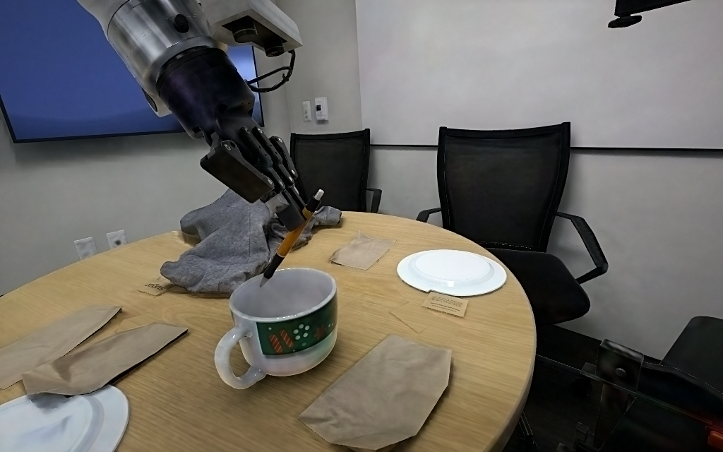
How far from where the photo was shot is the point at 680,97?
990 mm

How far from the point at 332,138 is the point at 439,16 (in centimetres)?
76.4

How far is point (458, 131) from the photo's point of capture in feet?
4.180

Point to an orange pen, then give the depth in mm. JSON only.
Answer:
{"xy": [310, 212], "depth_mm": 336}

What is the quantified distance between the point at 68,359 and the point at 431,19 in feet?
5.302

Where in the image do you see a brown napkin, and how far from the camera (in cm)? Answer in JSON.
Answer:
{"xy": [398, 383], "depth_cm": 35.4}

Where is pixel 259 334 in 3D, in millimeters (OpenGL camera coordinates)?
(-101, -108, -331)

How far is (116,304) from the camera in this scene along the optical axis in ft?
1.796

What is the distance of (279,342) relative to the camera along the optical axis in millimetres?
333

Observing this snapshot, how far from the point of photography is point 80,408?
1.085 feet

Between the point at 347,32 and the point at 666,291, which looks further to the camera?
the point at 347,32

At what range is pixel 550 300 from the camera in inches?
36.96

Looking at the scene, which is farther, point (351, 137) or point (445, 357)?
point (351, 137)

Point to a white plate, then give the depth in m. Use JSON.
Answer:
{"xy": [471, 270], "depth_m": 0.572}

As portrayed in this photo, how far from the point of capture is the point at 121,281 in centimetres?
63.1

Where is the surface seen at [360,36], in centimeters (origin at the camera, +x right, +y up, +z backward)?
(-0.5, 97.5, -171.3)

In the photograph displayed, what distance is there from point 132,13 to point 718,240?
59.71 inches

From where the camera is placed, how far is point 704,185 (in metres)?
1.021

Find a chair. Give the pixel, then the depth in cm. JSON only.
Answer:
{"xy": [498, 174], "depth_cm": 125.3}

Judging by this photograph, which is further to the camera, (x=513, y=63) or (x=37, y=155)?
(x=37, y=155)

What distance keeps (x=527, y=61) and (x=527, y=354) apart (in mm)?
1213
